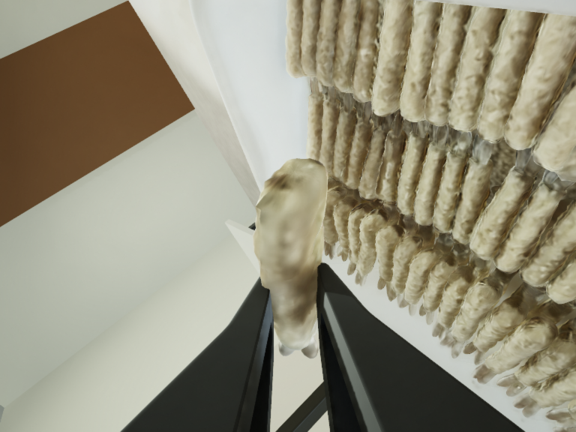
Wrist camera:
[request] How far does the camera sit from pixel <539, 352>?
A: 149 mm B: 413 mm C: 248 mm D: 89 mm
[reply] C: 248 mm
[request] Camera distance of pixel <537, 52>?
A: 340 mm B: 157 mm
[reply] B: 157 mm
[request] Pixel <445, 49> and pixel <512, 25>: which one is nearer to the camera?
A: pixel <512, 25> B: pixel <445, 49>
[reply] A: pixel <512, 25>
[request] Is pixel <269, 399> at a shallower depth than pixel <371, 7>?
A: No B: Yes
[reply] B: Yes
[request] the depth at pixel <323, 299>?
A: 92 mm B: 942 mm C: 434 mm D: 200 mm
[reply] A: 92 mm
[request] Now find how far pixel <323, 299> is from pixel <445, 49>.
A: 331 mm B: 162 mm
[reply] B: 162 mm
